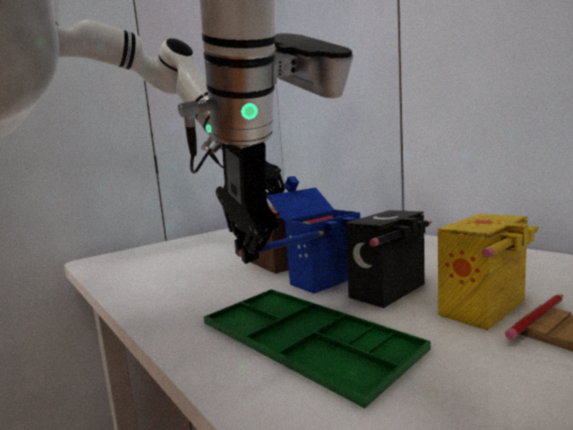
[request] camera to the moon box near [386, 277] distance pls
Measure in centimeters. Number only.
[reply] 44.8
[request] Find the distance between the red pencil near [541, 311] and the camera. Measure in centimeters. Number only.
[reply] 37.9
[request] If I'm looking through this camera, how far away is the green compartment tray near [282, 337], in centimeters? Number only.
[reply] 39.3
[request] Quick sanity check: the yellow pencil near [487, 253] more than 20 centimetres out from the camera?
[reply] yes
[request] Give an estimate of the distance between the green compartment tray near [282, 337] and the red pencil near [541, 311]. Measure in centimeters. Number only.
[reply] 26.7
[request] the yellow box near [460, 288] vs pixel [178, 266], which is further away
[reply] pixel [178, 266]
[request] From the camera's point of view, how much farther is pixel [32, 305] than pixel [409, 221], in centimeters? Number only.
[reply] 31.5
